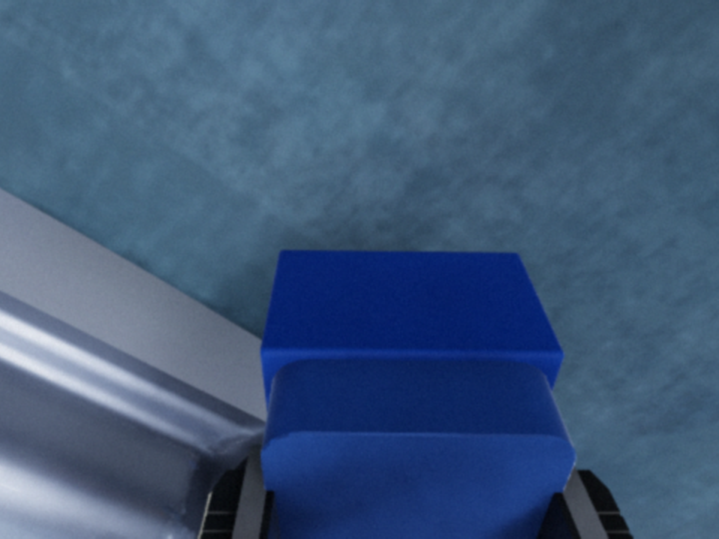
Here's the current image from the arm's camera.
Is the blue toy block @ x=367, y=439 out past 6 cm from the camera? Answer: yep
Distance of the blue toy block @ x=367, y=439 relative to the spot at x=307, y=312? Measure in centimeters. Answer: 3.4
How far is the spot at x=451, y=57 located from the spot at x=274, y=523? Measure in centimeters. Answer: 15.6
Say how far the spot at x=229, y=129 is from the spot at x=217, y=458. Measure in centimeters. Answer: 25.8
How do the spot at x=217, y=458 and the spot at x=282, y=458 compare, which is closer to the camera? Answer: spot at x=282, y=458
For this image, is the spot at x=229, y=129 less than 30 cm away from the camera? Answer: yep
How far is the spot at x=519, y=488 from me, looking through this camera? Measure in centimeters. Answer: 10.6
